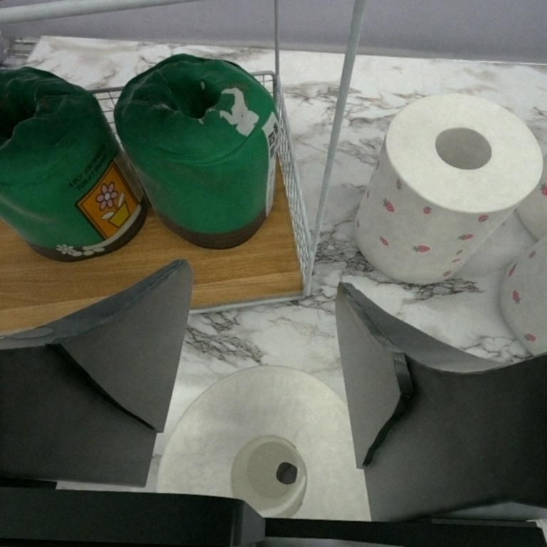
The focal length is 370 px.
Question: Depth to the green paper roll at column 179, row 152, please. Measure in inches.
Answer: 9.5 inches

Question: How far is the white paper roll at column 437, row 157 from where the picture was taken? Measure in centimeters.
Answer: 25.4 centimeters

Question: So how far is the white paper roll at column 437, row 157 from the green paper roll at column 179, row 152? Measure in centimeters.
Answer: 17.5 centimeters

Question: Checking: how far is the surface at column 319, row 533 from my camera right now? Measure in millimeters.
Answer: 67 millimeters

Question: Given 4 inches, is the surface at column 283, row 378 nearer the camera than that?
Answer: no

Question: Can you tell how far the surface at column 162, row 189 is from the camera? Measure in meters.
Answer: 0.280 meters

